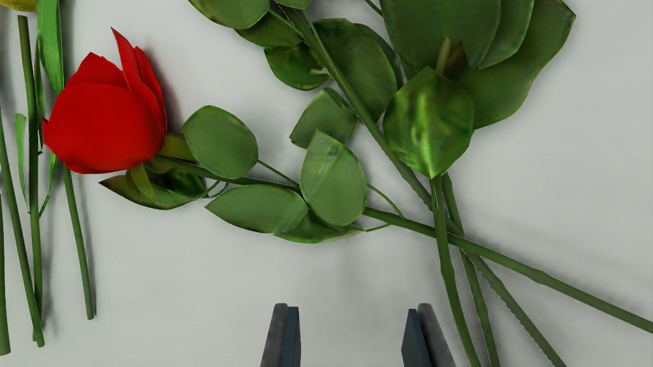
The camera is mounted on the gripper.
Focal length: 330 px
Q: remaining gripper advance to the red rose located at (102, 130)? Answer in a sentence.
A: Moving straight along its axis, the tool tip reaches the level of the red rose located at (102, 130) after 0.093m.
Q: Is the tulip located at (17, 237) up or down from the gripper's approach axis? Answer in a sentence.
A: In the tool frame, pointing straight at the tulip located at (17, 237) requires the gripper to move down.
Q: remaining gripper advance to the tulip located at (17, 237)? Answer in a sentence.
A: Moving straight along its axis, the tool tip reaches the level of the tulip located at (17, 237) after 0.109m.
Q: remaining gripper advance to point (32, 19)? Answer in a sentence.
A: Moving straight along its axis, the tool tip reaches the level of point (32, 19) after 0.173m.
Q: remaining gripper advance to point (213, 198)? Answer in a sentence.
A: Moving straight along its axis, the tool tip reaches the level of point (213, 198) after 0.110m.
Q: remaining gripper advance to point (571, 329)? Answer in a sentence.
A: Moving straight along its axis, the tool tip reaches the level of point (571, 329) after 0.050m.
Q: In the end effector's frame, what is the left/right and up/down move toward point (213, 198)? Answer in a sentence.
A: To center point (213, 198) on the tool axis, the gripper moves 0.079m to the left and 0.024m down.
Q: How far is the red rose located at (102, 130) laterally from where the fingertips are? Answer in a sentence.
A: The sideways correction needed to align the end effector with the red rose located at (102, 130) is 0.121m to the left.
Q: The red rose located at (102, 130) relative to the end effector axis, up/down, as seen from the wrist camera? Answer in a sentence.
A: From the hand camera's perspective, the red rose located at (102, 130) is offset from the gripper centerline by 0.028m up.
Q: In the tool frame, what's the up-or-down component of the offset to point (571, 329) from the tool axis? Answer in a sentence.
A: In the tool frame, the up-or-down offset from the tool line to point (571, 329) is 0.071m down.
